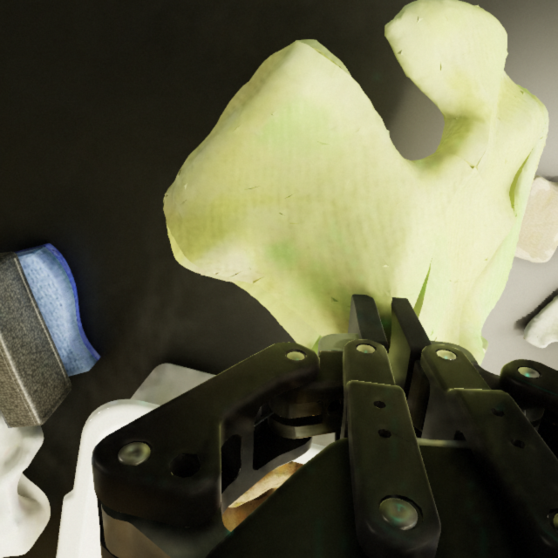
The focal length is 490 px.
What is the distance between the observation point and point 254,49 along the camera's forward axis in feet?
1.105

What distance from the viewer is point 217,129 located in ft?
0.554

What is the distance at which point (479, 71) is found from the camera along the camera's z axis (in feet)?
0.611

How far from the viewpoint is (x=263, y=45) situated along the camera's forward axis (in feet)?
1.101

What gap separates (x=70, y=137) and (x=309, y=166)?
26.7 centimetres

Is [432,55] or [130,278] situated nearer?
[432,55]

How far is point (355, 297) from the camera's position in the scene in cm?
16.4

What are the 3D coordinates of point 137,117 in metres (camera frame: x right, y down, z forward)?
(-0.103, -0.118, 0.358)

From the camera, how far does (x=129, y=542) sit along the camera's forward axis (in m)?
0.085

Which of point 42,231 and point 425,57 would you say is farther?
point 42,231

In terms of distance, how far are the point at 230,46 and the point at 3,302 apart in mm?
241

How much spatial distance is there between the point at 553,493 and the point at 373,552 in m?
0.031

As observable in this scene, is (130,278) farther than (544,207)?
Yes

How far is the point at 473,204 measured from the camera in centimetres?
20.5

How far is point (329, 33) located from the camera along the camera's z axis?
0.330 meters

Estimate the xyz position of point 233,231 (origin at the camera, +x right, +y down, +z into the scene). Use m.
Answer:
(-0.016, -0.017, 0.173)

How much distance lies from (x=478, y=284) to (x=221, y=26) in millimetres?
242

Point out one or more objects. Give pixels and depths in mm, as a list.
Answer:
- yellow-green cloth (365, 211): 174 mm
- blue sponge (73, 341): 410 mm
